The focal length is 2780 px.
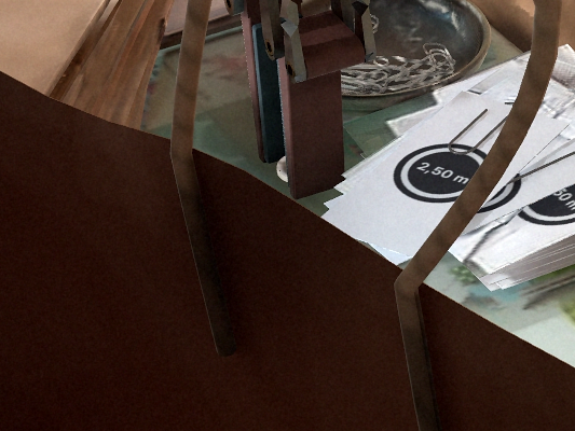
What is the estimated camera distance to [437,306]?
0.426 metres

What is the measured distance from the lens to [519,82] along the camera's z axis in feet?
3.367

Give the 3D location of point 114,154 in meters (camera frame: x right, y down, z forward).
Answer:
(-0.030, -0.011, 0.479)

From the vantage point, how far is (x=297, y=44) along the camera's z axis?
3.163 ft

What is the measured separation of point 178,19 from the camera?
3.706 feet

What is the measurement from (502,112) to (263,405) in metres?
0.527

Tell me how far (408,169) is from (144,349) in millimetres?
477

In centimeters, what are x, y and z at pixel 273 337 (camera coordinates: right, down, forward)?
(-0.2, 2.1, 47.8)

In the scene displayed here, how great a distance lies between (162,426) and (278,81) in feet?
1.589

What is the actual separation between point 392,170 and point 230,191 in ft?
1.735

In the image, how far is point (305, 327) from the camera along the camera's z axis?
0.466 metres

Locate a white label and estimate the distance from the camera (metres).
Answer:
(574, 113), 1.006 metres

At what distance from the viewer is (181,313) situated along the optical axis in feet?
1.635

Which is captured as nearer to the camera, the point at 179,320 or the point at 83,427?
the point at 179,320

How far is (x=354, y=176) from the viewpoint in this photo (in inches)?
39.15

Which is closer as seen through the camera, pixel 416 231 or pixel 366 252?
pixel 366 252

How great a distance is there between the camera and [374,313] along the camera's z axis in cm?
44.4
